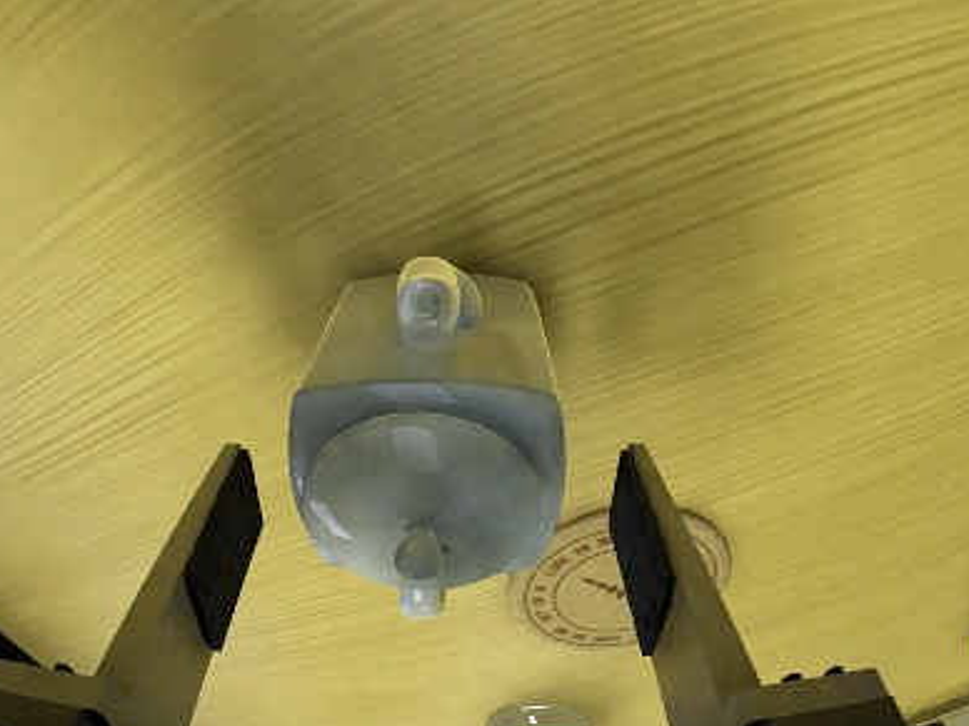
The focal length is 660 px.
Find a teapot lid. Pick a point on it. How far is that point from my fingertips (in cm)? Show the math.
Where the fingertips would meet: at (433, 489), depth ≈ 15.7 cm
Teapot lid: at (440, 517), depth ≈ 14.2 cm
Ahead = object depth − fingertip depth = 14.2 − 15.7 = -1.5 cm
Right of the fingertips ≈ 0.2 cm
Down from the fingertips ≈ 0.5 cm
Straight-line distance = √(ahead² + right² + down²) = √((-1.5)² + 0.2² + 0.5²) = 1.6 cm
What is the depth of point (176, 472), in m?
0.24
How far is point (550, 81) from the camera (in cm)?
15.4
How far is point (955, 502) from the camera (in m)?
0.25
